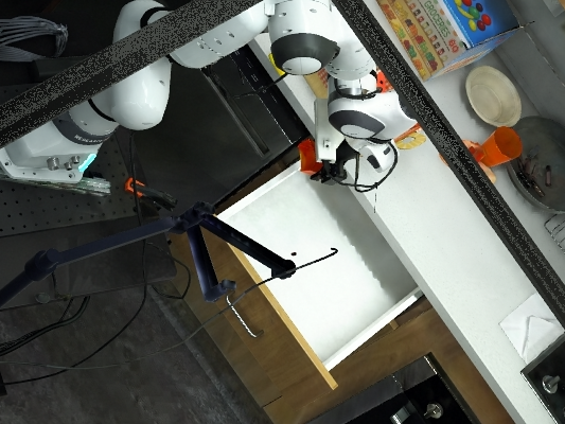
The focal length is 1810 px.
(1) The tied grey cable at (46,29) is less than 30 ft from camera, true? Yes or no?
Solution: yes
(2) Say the depth of the white bowl at (506,110). No need to be exact. Use a full sentence.
Solution: In camera coordinates, the white bowl at (506,110) has a depth of 14 ft.
(3) Work out how far point (106,123) is from the camera's viewpoint. No need to be exact. Use a full sentence.
Solution: The estimated depth of point (106,123) from the camera is 11 ft.
(4) What's the distance to point (507,264) from the camera position? No need to be exact. Use a full sentence.
Solution: Point (507,264) has a depth from the camera of 13 ft.
(5) What's the range from the camera to point (222,106)? No need to be exact. Use a full sentence.
Solution: The scene depth at point (222,106) is 13 ft.
(6) Find the depth of point (204,270). No need to be exact. Use a full sentence.
Solution: Point (204,270) appears at a camera distance of 11 ft.
(7) Estimate the camera's range to point (176,187). No need to be exact. Use a full sentence.
Solution: In this image, the depth of point (176,187) is roughly 14 ft.
(8) Depth to point (54,380), please. No need to be exact. Use a full sentence.
Solution: In this image, the depth of point (54,380) is roughly 14 ft.
